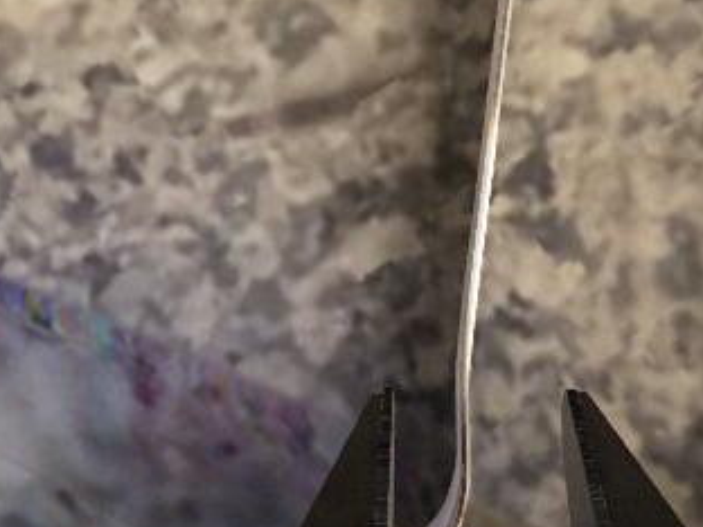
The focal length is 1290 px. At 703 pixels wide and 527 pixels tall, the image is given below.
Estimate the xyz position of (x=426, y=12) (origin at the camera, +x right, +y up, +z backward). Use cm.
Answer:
(1.0, 3.2, -16.1)

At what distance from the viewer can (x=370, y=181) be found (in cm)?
16.2

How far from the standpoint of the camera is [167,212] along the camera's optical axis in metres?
0.16

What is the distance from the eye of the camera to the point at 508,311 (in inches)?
6.33

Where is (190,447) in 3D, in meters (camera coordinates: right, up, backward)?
(-0.020, -0.022, -0.163)

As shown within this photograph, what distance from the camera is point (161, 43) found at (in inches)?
6.41

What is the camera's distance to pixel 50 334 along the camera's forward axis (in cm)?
16.4

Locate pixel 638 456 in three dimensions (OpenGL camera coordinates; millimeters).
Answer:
(36, -24, -160)

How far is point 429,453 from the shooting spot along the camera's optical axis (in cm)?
16.1

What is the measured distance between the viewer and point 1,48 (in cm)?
16.4

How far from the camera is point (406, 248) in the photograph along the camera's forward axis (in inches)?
6.35

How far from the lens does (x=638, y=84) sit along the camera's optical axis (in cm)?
16.0
